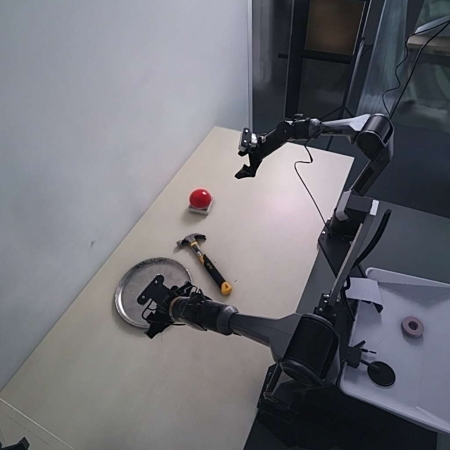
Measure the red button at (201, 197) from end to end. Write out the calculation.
Actual span ≈ 9.9 cm
Edge pixels: (198, 213), (203, 188)
Apparent span = √((203 − 198)² + (213 − 188)²) = 25 px
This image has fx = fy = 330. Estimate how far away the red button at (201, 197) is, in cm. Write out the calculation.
Distance from the camera = focal length × actual span ÷ apparent span = 330 × 9.9 ÷ 25 = 130.7 cm
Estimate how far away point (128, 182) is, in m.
1.192
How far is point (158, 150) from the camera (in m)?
1.306
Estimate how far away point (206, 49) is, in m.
1.401
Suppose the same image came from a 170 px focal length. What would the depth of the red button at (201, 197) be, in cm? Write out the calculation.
Distance from the camera = focal length × actual span ÷ apparent span = 170 × 9.9 ÷ 25 = 67.3 cm
